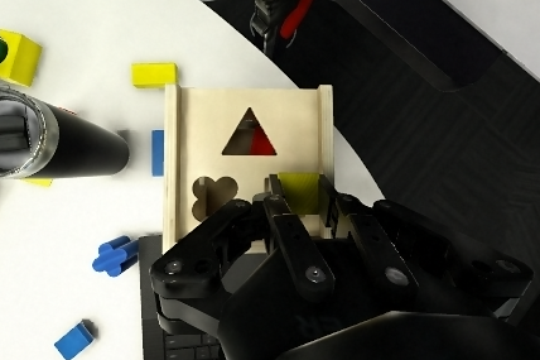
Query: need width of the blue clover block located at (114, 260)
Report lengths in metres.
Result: 0.051
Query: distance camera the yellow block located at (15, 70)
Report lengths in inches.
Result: 11.7
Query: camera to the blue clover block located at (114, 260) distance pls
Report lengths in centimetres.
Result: 27.3
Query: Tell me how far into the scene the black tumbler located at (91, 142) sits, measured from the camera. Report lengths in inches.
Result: 9.1
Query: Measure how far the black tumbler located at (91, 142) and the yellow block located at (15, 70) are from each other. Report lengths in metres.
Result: 0.191
